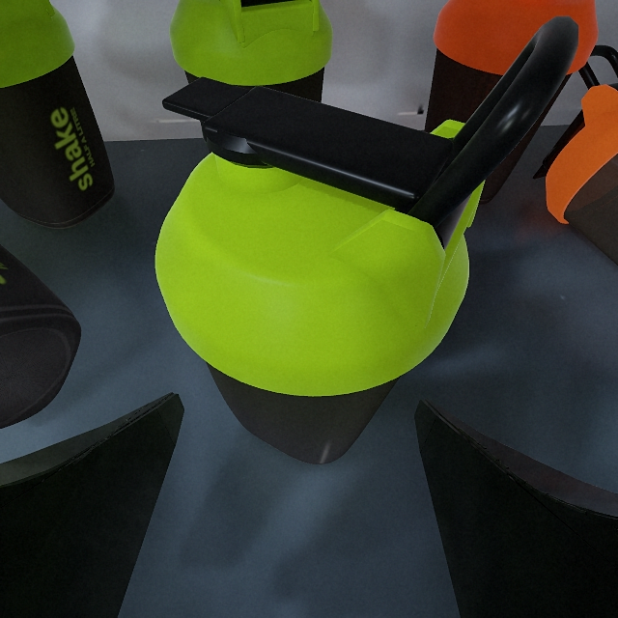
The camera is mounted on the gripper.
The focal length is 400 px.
**Question:** Where does the spot at pixel (x=515, y=23) sit laterally compared with the fingertips in mm?
**Answer:** right: 101mm

**Question:** Please report the left/right offset of the spot at pixel (x=341, y=129) from the gripper. I need it in mm.
**Answer:** right: 11mm

**Question:** How far must I push the gripper forward so the fingertips line up with the spot at pixel (x=341, y=129) in mm?
**Answer:** 8mm

**Question:** how far do the fingers have to go forward to get to the spot at pixel (x=310, y=63)
I need it in mm.
**Answer:** 147mm

**Question:** Are the gripper and the spot at pixel (x=310, y=63) aligned to within 33mm? Answer yes or no.
**Answer:** no

